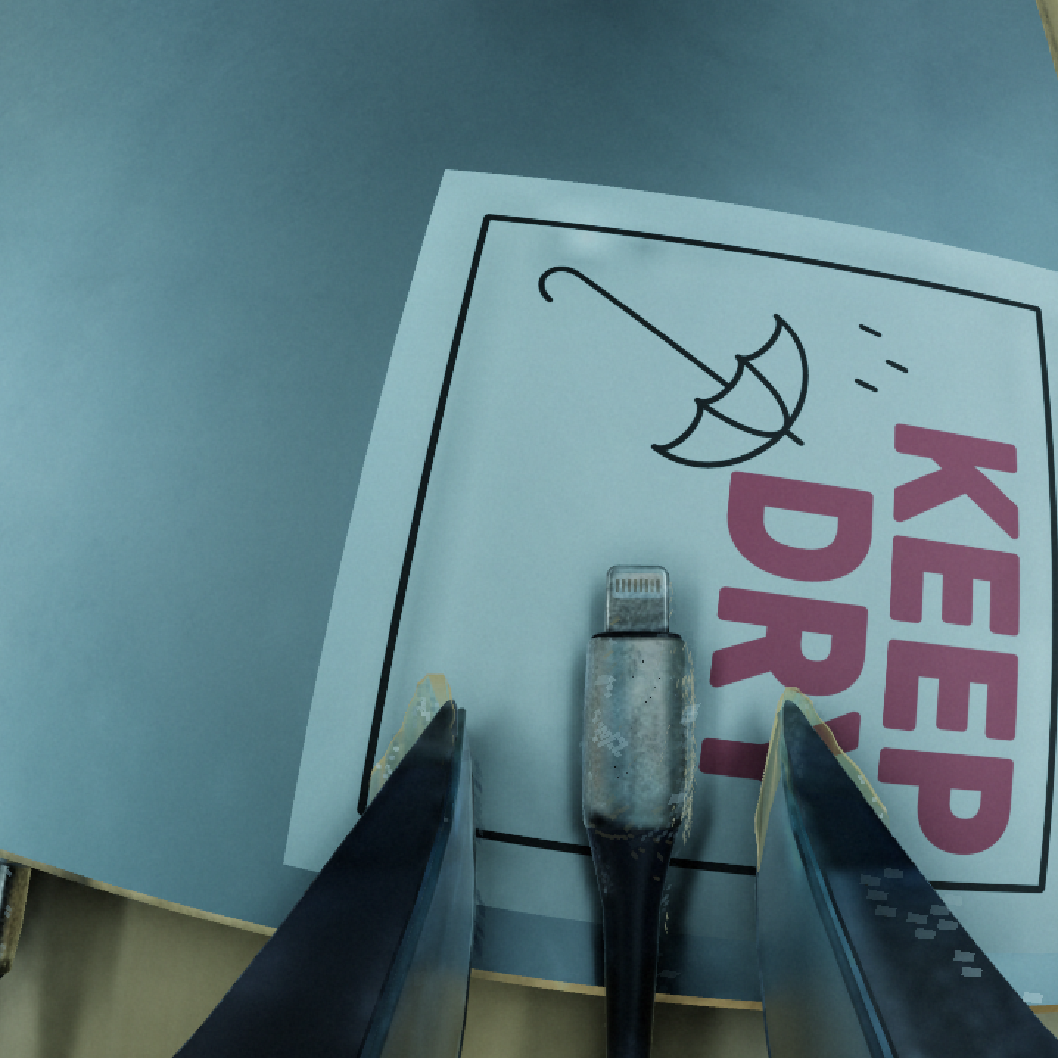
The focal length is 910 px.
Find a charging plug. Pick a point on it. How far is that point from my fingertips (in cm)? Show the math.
Where the fingertips would meet: pixel (610, 746), depth ≈ 9.1 cm
Charging plug: pixel (650, 753), depth ≈ 8.6 cm
Forward = object depth − fingertip depth = 8.6 − 9.1 = -0.5 cm
Right of the fingertips ≈ 0.4 cm
Down from the fingertips ≈ 0.0 cm
Straight-line distance = √(forward² + right² + down²) = √((-0.5)² + 0.4² + 0.0²) = 0.6 cm
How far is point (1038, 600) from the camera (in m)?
0.099
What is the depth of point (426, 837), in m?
0.070
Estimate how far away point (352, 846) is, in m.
0.068
